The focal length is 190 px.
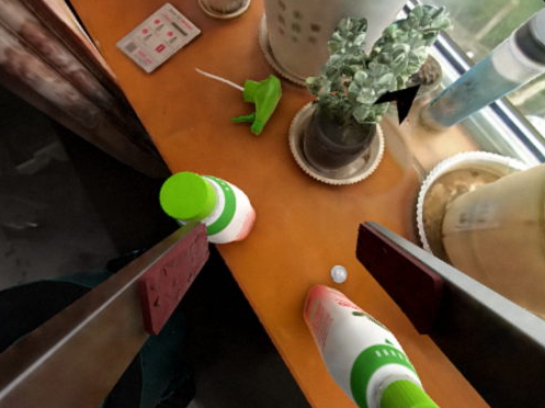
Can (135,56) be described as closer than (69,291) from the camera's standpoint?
Yes

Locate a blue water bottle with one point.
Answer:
(445,106)

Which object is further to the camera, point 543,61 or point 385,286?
point 543,61

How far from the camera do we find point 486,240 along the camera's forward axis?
0.221 m

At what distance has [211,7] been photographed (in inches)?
13.82

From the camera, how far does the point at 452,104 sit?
28.8 cm

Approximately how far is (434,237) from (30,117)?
4.660 ft

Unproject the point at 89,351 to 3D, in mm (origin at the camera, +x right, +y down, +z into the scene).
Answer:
(-32, 26, 33)

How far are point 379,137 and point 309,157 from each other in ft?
0.407

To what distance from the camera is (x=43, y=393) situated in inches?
1.03

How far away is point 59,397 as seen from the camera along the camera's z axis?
2.8cm

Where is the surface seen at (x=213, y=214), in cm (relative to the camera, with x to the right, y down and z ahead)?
(-4.2, 0.7, 13.2)

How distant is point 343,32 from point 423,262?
0.274m

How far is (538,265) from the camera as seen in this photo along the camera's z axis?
0.175 meters

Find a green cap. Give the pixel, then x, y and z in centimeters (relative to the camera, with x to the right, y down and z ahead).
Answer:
(200, 199), at (-4.5, -0.3, 11.5)

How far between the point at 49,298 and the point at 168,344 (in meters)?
0.293

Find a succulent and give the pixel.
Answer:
(354, 120)

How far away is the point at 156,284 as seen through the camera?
4.7cm

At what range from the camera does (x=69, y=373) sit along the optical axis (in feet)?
0.097

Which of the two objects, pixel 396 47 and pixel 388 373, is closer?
pixel 388 373
